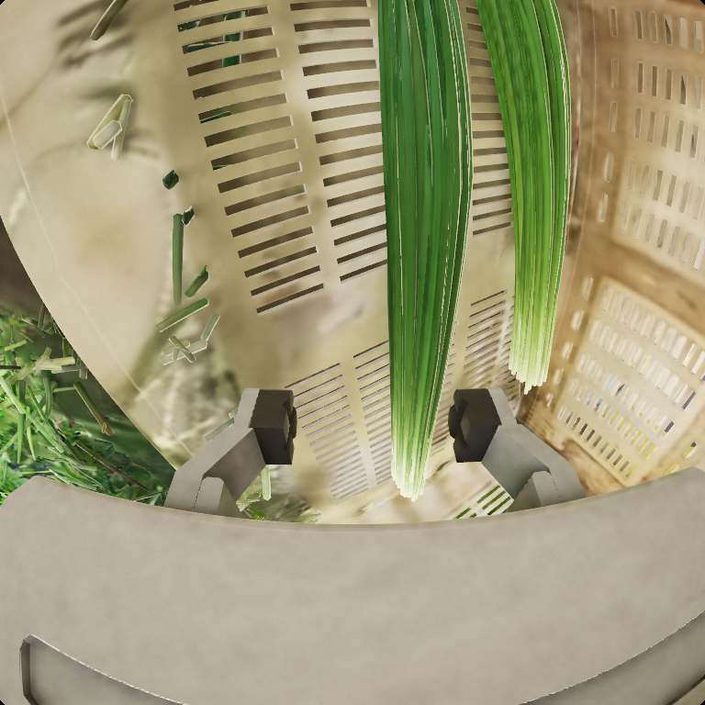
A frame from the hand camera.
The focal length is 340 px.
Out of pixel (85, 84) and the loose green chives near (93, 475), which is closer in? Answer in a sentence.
Looking at pixel (85, 84) and the loose green chives near (93, 475), what sits nearer the lens is pixel (85, 84).
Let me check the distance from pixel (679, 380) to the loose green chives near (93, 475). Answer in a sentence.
A straight line from pixel (679, 380) to the loose green chives near (93, 475) would be 48.6 cm long.
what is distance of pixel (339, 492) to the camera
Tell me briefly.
From the lens, pixel (339, 492) is about 31.9 cm away.
